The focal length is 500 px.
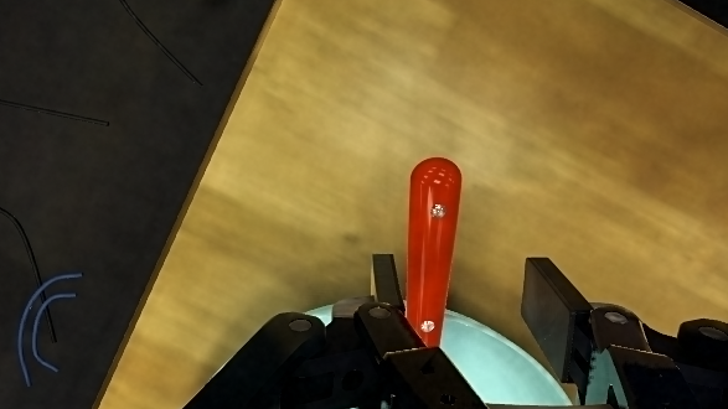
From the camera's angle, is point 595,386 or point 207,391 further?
point 595,386

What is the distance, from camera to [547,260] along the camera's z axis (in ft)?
0.525

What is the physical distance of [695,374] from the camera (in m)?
0.114

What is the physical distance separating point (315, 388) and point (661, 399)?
68mm

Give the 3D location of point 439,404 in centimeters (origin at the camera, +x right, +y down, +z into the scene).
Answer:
(1.2, 3.2, 8.4)

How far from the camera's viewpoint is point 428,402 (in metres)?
0.084

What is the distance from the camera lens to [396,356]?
9.6 cm

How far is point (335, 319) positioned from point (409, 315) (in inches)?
2.83

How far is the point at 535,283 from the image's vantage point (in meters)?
0.157

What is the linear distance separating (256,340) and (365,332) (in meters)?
0.024

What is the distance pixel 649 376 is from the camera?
9.3cm

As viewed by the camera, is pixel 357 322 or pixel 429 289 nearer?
pixel 357 322

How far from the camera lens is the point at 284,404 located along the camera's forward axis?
0.375 ft

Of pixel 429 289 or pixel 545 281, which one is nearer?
pixel 545 281

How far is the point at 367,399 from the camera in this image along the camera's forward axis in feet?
0.391

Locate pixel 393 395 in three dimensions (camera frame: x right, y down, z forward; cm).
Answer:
(0.5, 3.5, 9.4)

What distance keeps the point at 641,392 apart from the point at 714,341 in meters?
0.037
